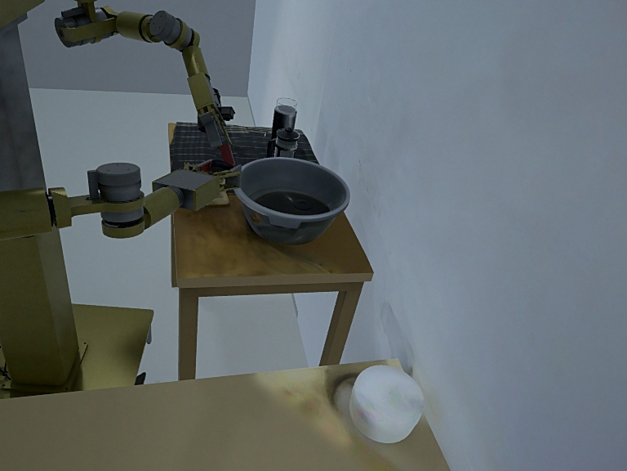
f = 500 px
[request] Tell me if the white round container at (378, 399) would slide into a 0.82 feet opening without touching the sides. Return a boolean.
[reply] true
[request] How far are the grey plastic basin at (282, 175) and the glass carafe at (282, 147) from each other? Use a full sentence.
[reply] The 3D distance between the grey plastic basin at (282, 175) and the glass carafe at (282, 147) comes to 0.4 feet.
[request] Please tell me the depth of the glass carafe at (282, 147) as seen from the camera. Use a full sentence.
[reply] The camera is separated from the glass carafe at (282, 147) by 5.0 feet.
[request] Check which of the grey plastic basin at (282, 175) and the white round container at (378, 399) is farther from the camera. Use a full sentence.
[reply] Depth comparison of the grey plastic basin at (282, 175) and the white round container at (378, 399): the farther is the grey plastic basin.
